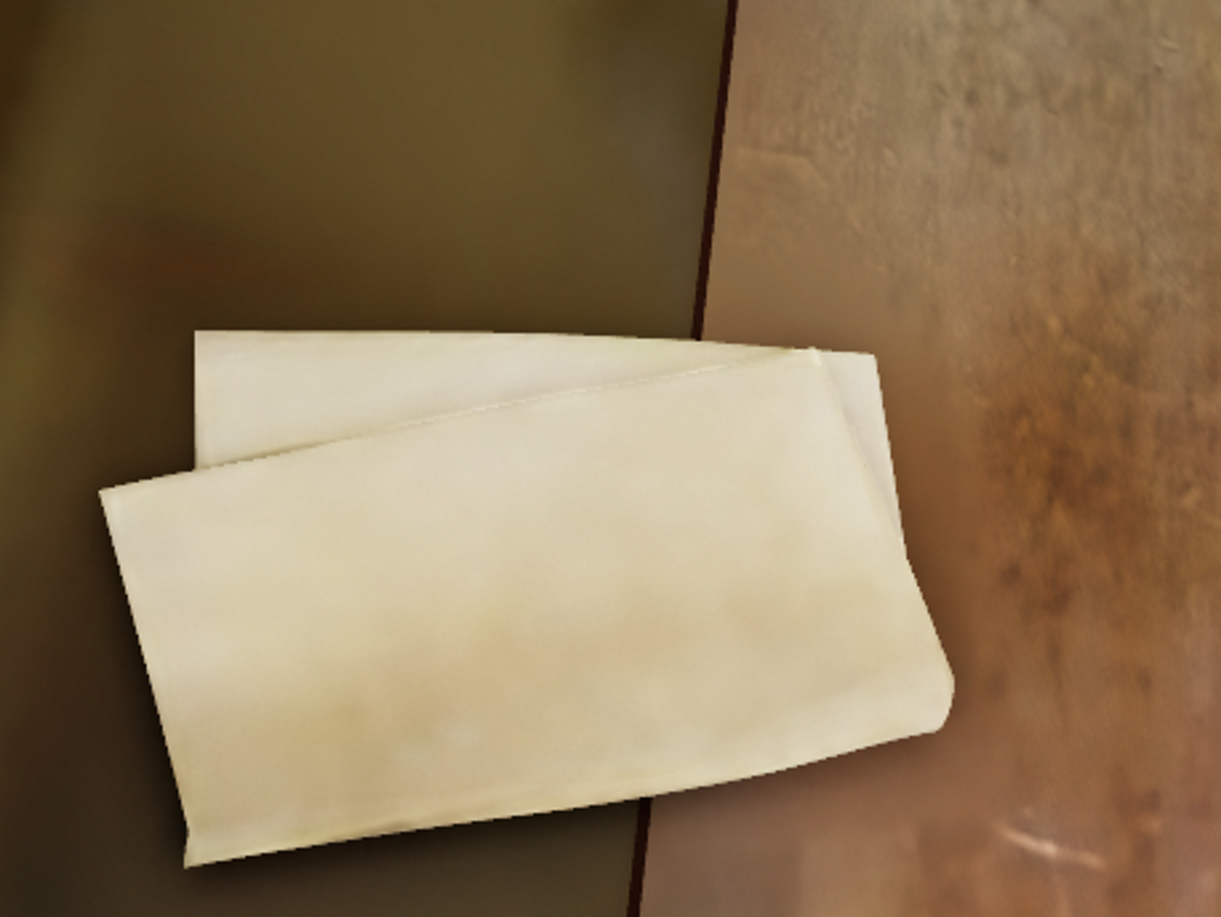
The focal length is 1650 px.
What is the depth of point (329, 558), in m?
0.36
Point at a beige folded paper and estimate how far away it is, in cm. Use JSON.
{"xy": [646, 515], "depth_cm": 37.9}
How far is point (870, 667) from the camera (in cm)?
37.5
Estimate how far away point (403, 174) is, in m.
0.41
